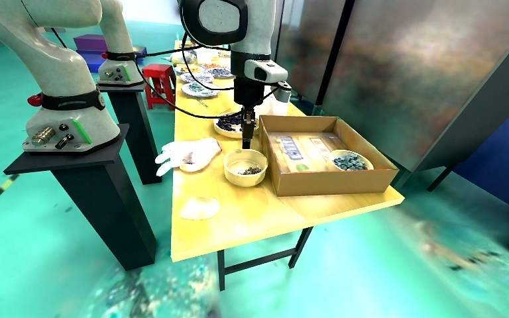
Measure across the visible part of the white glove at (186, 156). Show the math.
Actual size ≈ 18.5 cm
Edge pixels: (155, 160), (219, 152)
Size in pixels = √((219 − 155)² + (160 − 152)²) = 64 px
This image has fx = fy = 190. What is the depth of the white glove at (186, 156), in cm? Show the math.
Depth = focal length × actual size ÷ size in pixels = 190 × 18.5 ÷ 64 = 54.9 cm
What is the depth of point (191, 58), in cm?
156.2
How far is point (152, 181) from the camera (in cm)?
140.7
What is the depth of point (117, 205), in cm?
68.5
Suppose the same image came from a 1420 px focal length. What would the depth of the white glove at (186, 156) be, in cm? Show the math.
Depth = focal length × actual size ÷ size in pixels = 1420 × 18.5 ÷ 64 = 410.5 cm
